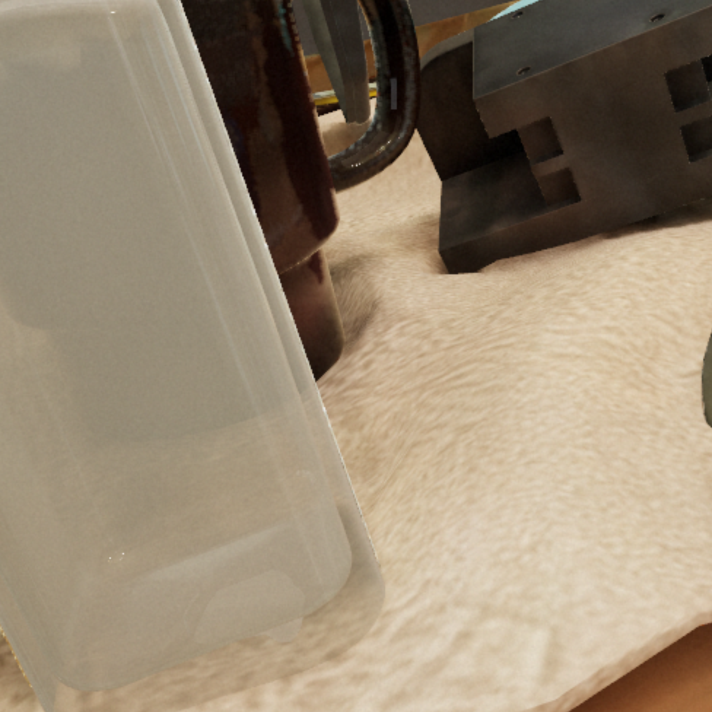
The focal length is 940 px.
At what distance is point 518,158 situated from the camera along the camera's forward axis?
25.0cm

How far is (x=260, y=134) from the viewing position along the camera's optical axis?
16.8 centimetres

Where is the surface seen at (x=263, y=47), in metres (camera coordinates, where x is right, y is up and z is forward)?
(-0.016, 0.055, 0.167)

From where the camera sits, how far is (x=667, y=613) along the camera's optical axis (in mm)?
95

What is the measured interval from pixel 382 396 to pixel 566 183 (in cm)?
8.6

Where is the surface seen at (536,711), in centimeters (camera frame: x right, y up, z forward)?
(1.7, -3.4, 8.9)

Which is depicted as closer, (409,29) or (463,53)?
(409,29)

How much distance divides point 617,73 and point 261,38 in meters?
0.080

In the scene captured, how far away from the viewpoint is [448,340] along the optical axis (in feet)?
0.557

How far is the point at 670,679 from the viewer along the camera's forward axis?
0.103 m

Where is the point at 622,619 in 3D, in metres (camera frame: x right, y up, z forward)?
(0.027, -0.027, 0.096)

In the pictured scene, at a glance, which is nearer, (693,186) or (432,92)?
(693,186)

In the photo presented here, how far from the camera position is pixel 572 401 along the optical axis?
0.134m

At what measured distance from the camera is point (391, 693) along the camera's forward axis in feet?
0.323

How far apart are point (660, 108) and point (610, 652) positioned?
0.145m

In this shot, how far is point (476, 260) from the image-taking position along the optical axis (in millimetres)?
233

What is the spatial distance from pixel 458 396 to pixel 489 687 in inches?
2.36

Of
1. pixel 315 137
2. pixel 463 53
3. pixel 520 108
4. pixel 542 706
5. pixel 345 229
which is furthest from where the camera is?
pixel 345 229

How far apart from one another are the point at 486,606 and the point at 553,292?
3.21 inches

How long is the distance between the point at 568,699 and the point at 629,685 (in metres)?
0.017

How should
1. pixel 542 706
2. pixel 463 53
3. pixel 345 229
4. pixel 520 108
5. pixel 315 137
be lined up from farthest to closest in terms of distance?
pixel 345 229, pixel 463 53, pixel 520 108, pixel 315 137, pixel 542 706

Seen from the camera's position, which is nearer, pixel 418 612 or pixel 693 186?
pixel 418 612

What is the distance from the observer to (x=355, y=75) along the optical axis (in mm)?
106
